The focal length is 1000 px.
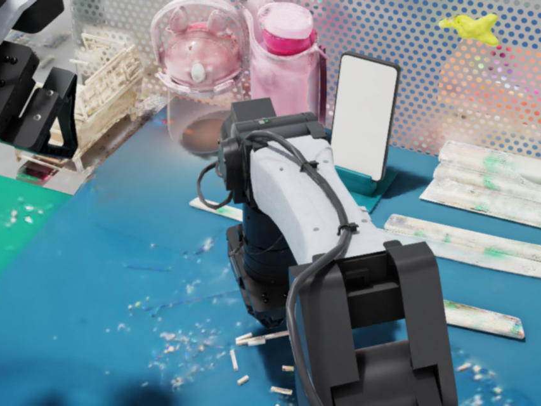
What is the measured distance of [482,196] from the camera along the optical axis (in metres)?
1.184

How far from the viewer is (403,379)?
62.3cm

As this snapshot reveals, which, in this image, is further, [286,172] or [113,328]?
[113,328]

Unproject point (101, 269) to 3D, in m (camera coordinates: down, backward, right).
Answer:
(0.074, -1.117, -0.187)

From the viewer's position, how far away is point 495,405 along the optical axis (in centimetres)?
96.7

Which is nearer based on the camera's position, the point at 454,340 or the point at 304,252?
the point at 304,252

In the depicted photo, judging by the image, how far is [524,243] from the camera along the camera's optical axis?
1129 mm

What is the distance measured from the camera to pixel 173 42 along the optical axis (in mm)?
1194

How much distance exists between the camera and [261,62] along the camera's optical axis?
115.3 cm

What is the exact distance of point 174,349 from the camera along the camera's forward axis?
1.028 m

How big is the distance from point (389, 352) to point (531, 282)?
0.502m

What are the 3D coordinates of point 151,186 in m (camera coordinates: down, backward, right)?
(-0.020, -1.225, -0.145)

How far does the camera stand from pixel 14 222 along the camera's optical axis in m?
1.179

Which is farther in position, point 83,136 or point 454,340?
point 83,136

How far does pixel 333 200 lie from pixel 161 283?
1.498 feet

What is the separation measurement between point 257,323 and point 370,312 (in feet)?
1.382

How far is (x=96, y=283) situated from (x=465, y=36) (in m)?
0.492

